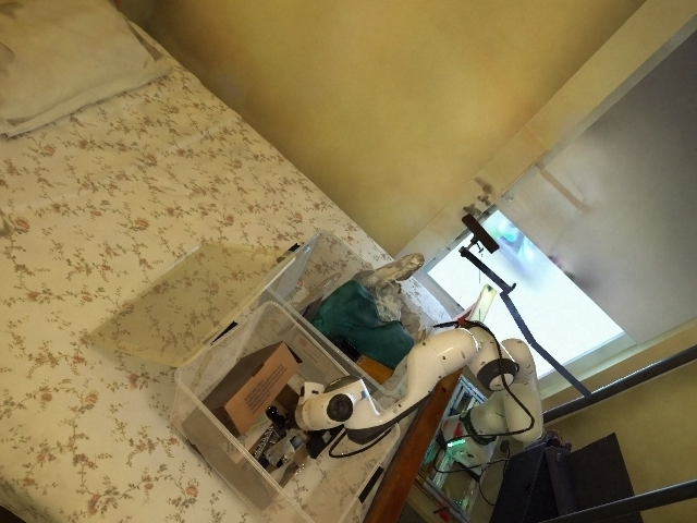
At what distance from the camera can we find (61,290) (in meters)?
1.435

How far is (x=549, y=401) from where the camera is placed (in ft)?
8.062

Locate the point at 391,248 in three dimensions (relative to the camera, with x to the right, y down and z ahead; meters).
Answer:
(0.220, -0.064, 2.555)

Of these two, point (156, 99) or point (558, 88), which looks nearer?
point (558, 88)

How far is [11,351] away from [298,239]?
106.4 cm

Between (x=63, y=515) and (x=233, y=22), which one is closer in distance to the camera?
(x=63, y=515)

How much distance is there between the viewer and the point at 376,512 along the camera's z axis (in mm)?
1441

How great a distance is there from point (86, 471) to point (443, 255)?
68.86 inches

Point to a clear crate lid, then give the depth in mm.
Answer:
(164,318), 1400 mm

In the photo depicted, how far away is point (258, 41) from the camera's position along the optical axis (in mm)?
2410

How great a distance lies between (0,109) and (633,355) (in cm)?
253.3

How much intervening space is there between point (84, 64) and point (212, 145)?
53.2 cm

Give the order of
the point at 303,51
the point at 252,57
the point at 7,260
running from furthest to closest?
the point at 252,57, the point at 303,51, the point at 7,260

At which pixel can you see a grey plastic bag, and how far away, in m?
(379, 287), 1.786 m

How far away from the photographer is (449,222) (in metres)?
2.301

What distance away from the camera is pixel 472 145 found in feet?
6.868

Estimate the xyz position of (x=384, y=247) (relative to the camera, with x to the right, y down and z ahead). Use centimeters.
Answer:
(18.8, -7.0, 257.3)

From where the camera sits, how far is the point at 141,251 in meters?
1.643

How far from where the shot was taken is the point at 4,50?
1.548m
